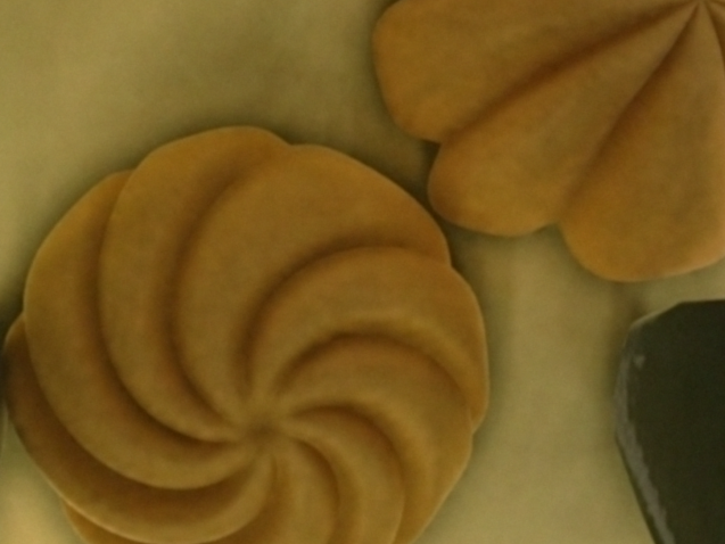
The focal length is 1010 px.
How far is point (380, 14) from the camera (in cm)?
9.1
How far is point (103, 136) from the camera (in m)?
0.091
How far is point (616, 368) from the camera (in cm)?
9.5
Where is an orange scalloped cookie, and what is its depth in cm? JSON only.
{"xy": [302, 442], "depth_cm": 7.6}
